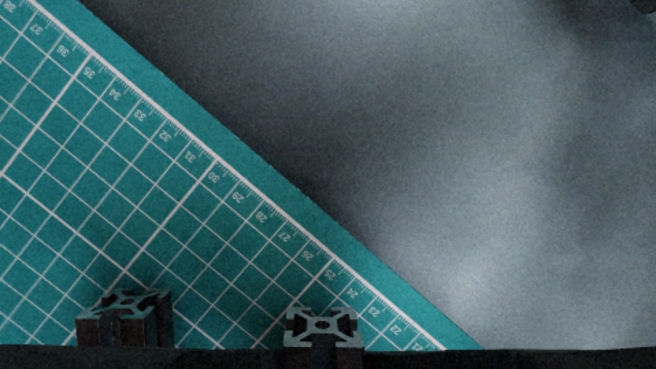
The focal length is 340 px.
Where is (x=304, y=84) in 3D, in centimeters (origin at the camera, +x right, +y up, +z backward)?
(-0.8, 3.2, -11.0)

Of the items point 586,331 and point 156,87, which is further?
point 586,331

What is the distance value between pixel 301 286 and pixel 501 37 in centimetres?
10.3

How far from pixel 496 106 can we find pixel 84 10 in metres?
0.133

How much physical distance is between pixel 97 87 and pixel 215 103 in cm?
3.6

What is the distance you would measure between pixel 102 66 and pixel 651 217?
0.610 feet

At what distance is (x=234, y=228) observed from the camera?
11.1 cm

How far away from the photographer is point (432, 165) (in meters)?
0.116

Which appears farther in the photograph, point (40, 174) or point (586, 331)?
point (586, 331)

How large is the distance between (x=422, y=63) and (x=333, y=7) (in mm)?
33

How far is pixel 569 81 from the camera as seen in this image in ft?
0.380

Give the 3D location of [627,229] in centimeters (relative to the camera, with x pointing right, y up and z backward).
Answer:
(10.1, -1.5, -12.3)

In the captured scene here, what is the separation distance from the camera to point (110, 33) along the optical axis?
101 mm

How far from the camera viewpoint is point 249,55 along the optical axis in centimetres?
10.8

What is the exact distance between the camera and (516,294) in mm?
124

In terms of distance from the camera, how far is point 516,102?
115 mm

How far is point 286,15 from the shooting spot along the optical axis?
10.7 centimetres

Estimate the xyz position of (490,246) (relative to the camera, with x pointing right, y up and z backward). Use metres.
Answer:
(0.055, -0.021, -0.121)

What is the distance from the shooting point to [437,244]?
0.120 meters
